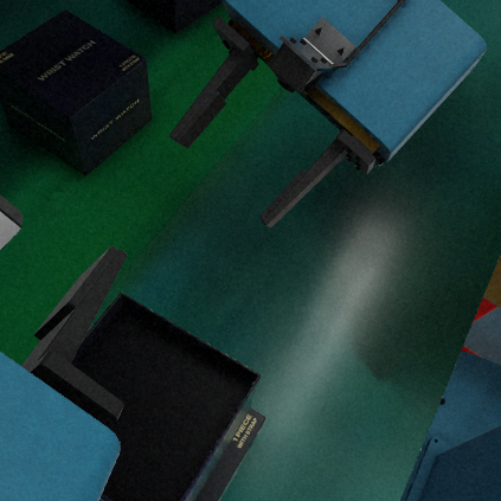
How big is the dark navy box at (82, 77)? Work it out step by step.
True span ≈ 12.4 cm
Opposite edges: (19, 132), (122, 43)
Apparent span = sqrt((122 - 19)^2 + (132 - 43)^2) = 136 px
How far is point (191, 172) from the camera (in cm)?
51.0
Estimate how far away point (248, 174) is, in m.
0.518
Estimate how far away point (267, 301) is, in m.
0.459
